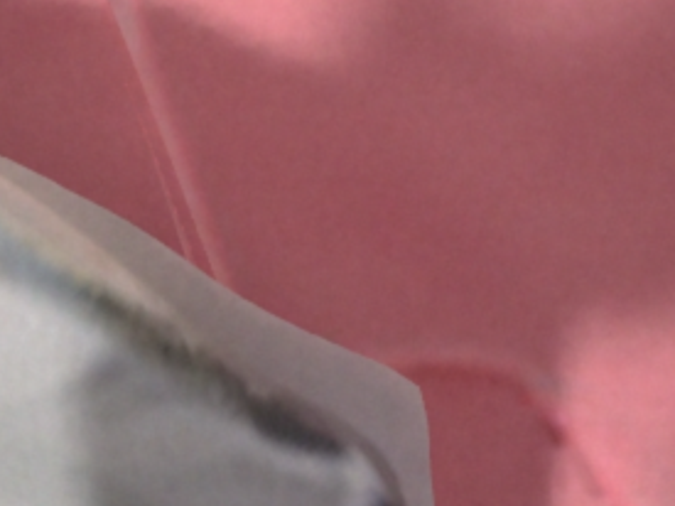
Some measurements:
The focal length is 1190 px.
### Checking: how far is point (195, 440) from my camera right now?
10.3 cm

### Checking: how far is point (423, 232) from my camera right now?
15.0 cm

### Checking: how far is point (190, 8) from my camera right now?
15.5 cm

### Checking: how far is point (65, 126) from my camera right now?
16.0 cm

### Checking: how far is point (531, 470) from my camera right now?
15.7 cm

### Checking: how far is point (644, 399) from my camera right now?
14.9 cm

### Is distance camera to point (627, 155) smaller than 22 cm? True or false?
true

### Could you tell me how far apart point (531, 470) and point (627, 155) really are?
4.4 cm

